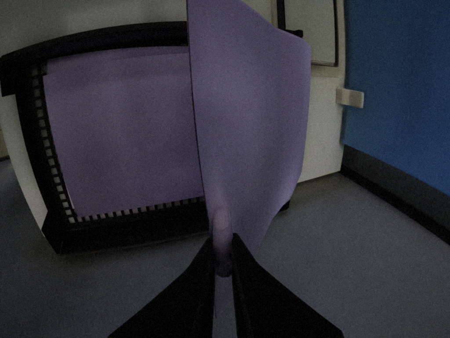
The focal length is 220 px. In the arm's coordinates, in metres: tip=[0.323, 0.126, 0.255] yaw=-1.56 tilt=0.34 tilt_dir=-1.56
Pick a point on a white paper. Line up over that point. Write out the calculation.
White paper: pixel (85, 58)
Where the gripper would land: (169, 135)
Error right in the picture ≈ -0.100 m
Error up in the picture ≈ 0.117 m
Picture right, in the arm's axes = (cos(yaw), sin(yaw)) = (cos(-1.56), sin(-1.56)) = (0.011, -1.000)
Picture up, in the arm's axes = (-sin(yaw), cos(yaw)) = (1.000, 0.011)
Move = error right × picture right + error up × picture up = -0.100 × (0.011, -1.000) + 0.117 × (1.000, 0.011) = (0.116, 0.101) m
New position = tip + move = (0.323, 0.126) + (0.116, 0.101) = (0.439, 0.227) m
Length of the move = √(0.116² + 0.101²) = 0.154 m
Lined up to begin with (within 0.02 m)? 0.154 ≥ 0.02, so no
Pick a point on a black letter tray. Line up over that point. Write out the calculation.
Black letter tray: pixel (81, 244)
Where the gripper would land: (169, 135)
Error right in the picture ≈ -0.163 m
Error up in the picture ≈ -0.132 m
Picture right, in the arm's axes = (cos(yaw), sin(yaw)) = (cos(-1.56), sin(-1.56)) = (0.011, -1.000)
Picture up, in the arm's axes = (-sin(yaw), cos(yaw)) = (1.000, 0.011)
Move = error right × picture right + error up × picture up = -0.163 × (0.011, -1.000) + (-0.132) × (1.000, 0.011) = (-0.134, 0.162) m
New position = tip + move = (0.323, 0.126) + (-0.134, 0.162) = (0.189, 0.288) m
Length of the move = √((-0.134)² + 0.162²) = 0.210 m
Lined up to begin with (within 0.02 m)? 0.210 ≥ 0.02, so no
